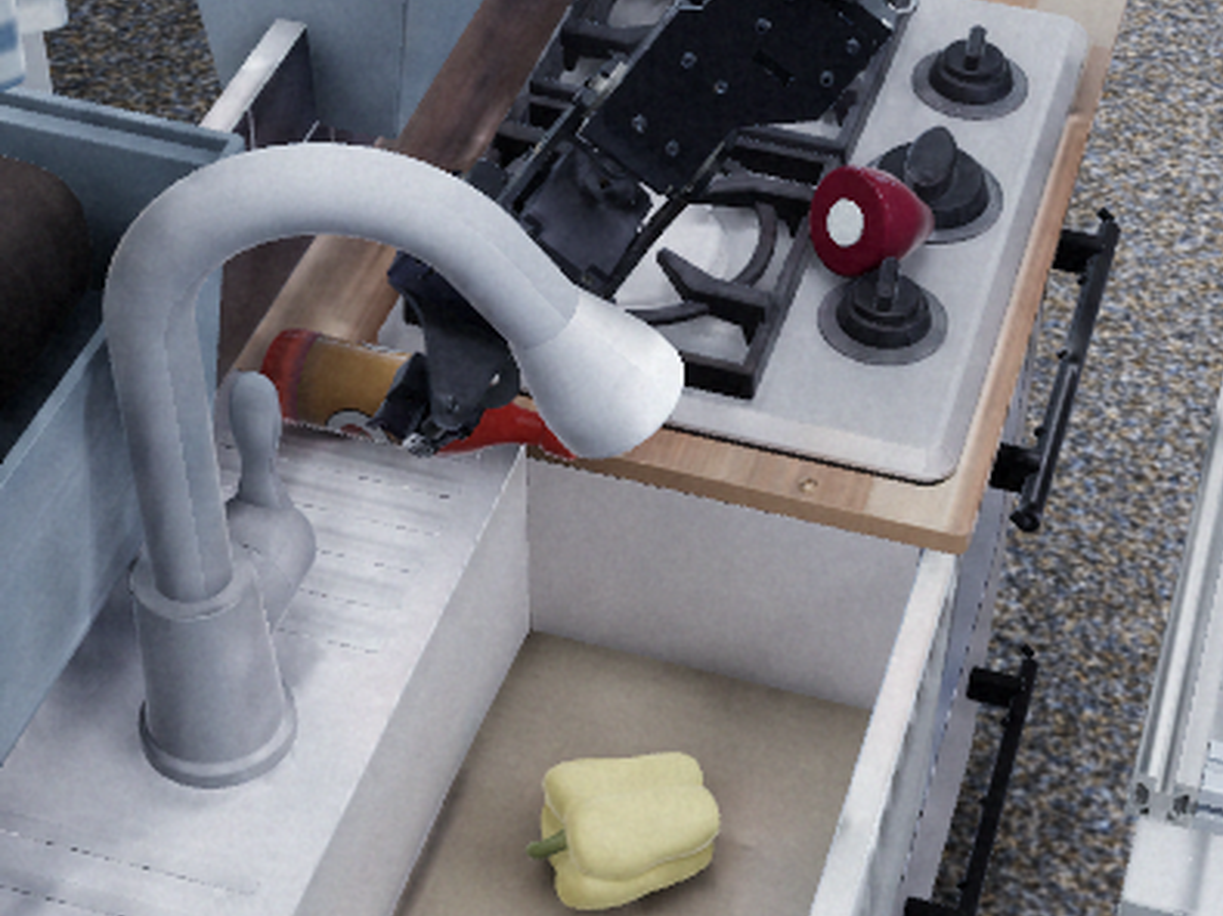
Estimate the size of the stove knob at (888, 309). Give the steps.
Physical span ≈ 3.2 cm
Edge pixels: (851, 338), (919, 287)
Span in the image = √((919 − 851)² + (338 − 287)²) = 85 px
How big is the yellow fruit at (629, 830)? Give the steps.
Physical span ≈ 6.1 cm
Edge pixels: (542, 837), (721, 824)
Span in the image = √((721 − 542)² + (837 − 824)²) = 179 px
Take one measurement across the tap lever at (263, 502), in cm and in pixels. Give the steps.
Physical span ≈ 6.1 cm
Edge pixels: (232, 386), (282, 572)
Span in the image = √((282 − 232)² + (572 − 386)²) = 193 px
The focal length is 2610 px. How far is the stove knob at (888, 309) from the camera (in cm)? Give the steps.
Depth = focal length × physical span ÷ span in the image = 2610 × 3.2 ÷ 85 = 98.3 cm
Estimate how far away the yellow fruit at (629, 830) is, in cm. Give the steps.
Depth = focal length × physical span ÷ span in the image = 2610 × 6.1 ÷ 179 = 88.9 cm
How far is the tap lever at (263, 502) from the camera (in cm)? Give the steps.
Depth = focal length × physical span ÷ span in the image = 2610 × 6.1 ÷ 193 = 82.5 cm
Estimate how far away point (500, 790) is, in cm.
93.5
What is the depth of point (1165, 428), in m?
1.73
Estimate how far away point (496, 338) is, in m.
0.85
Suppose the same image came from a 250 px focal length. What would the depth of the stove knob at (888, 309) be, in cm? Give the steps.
Depth = focal length × physical span ÷ span in the image = 250 × 3.2 ÷ 85 = 9.4 cm
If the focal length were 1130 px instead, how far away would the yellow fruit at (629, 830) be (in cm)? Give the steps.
Depth = focal length × physical span ÷ span in the image = 1130 × 6.1 ÷ 179 = 38.5 cm
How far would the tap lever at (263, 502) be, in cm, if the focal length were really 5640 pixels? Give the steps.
Depth = focal length × physical span ÷ span in the image = 5640 × 6.1 ÷ 193 = 178.3 cm
